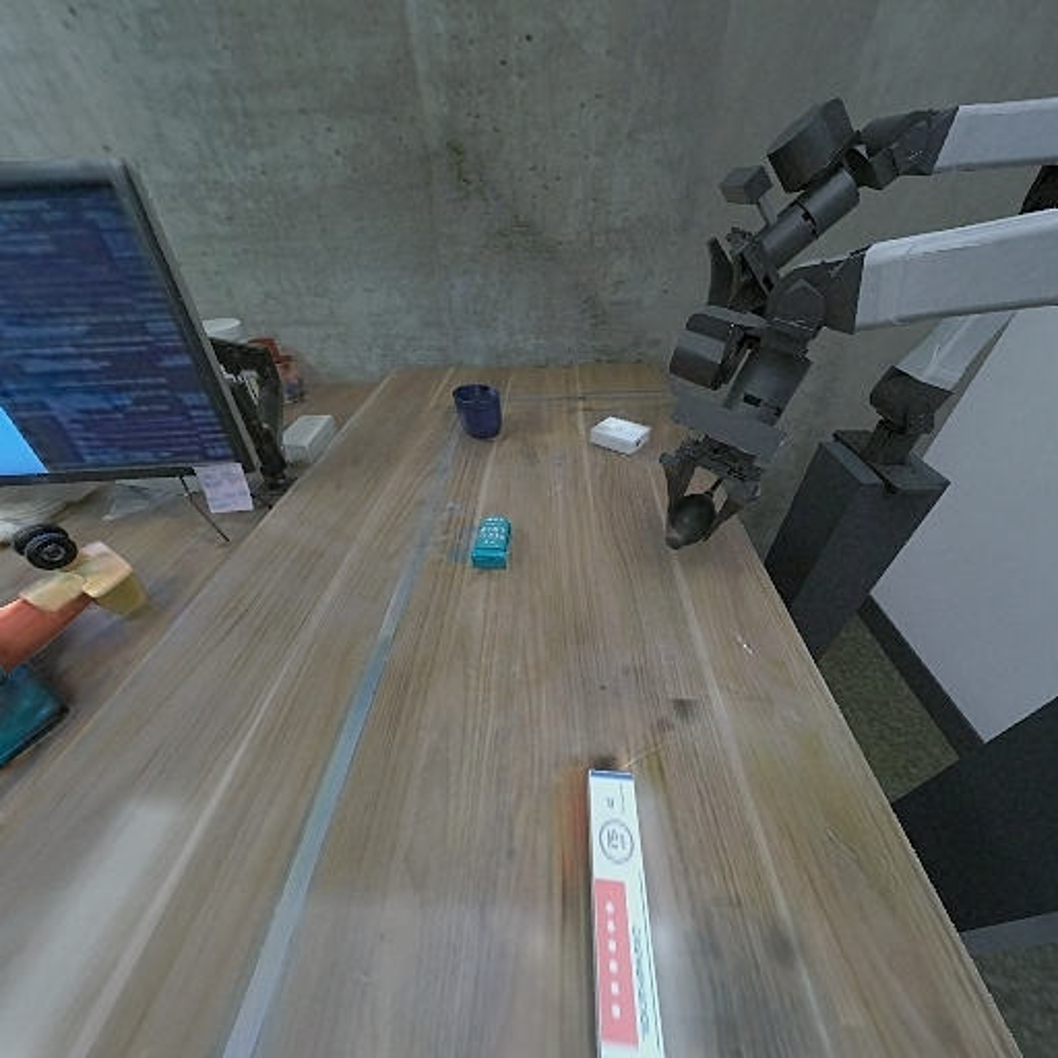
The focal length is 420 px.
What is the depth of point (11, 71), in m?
0.850
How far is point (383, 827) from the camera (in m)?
0.338
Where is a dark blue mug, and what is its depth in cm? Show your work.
Location: (470, 397)
Edge pixels: (457, 412), (502, 412)
Apparent size = 502 - 457 = 45 px
Actual size ≈ 8.7 cm
Depth = focal length · actual size / apparent size = 420 · 8.7 / 45 = 81.2 cm
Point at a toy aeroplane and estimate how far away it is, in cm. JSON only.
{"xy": [87, 581], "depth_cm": 50.5}
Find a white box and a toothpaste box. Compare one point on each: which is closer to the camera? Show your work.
White box: pixel (610, 432), depth ≈ 77.0 cm
Toothpaste box: pixel (610, 914), depth ≈ 27.2 cm
Comparison: 27.2 < 77.0
Closer: toothpaste box
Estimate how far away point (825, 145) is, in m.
0.465
